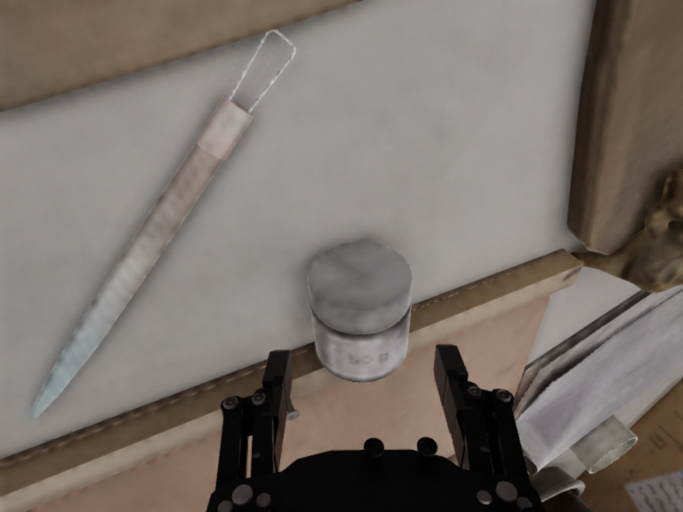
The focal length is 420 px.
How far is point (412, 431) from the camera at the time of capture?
1.265ft

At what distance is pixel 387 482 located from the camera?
0.389ft

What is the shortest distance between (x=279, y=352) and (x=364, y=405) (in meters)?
0.17

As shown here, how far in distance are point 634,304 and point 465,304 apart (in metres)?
0.24

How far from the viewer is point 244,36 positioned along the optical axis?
13.8cm

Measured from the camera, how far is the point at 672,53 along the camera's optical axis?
0.20m

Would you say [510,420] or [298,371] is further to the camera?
[298,371]

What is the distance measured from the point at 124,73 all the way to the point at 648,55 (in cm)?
22.2

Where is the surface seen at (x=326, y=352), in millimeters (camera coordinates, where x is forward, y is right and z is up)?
(210, -7, -48)

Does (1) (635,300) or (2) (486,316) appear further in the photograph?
(1) (635,300)

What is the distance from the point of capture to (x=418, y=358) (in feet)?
1.02

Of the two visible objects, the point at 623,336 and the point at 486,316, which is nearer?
the point at 486,316

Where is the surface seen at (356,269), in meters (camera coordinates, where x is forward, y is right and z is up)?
(0.202, 0.007, -0.007)

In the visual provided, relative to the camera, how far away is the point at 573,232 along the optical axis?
0.940ft

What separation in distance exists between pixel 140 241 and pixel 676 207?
0.957ft

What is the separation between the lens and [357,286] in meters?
0.19

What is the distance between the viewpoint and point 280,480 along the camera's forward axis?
12.0 centimetres
